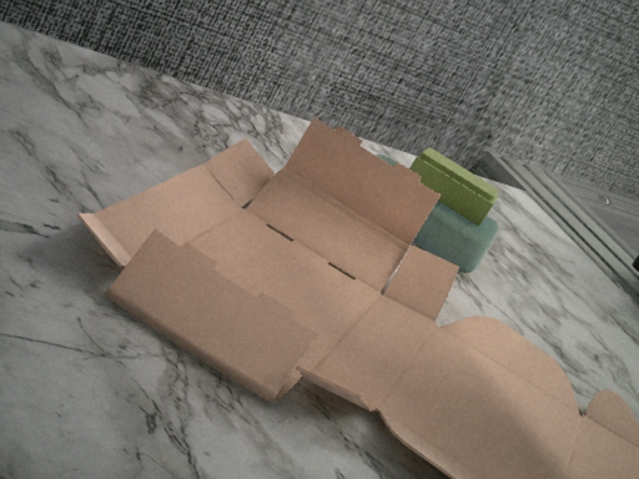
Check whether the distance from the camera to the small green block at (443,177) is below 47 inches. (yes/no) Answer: Yes
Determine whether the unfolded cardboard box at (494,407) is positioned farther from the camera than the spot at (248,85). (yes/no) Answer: No
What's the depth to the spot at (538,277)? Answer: Looking through the camera, the spot at (538,277) is about 36.2 inches away.
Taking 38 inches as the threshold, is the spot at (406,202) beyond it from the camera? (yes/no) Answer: No
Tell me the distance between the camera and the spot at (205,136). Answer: Seen from the camera, the spot at (205,136) lies at a depth of 33.0 inches.
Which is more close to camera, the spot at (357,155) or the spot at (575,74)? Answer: Of the spot at (357,155) and the spot at (575,74), the one in front from the camera's view is the spot at (357,155).
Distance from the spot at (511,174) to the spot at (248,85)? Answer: As the crow flies, the spot at (248,85) to the spot at (511,174) is 10.7 inches.
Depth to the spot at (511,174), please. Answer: Seen from the camera, the spot at (511,174) lies at a depth of 44.8 inches.
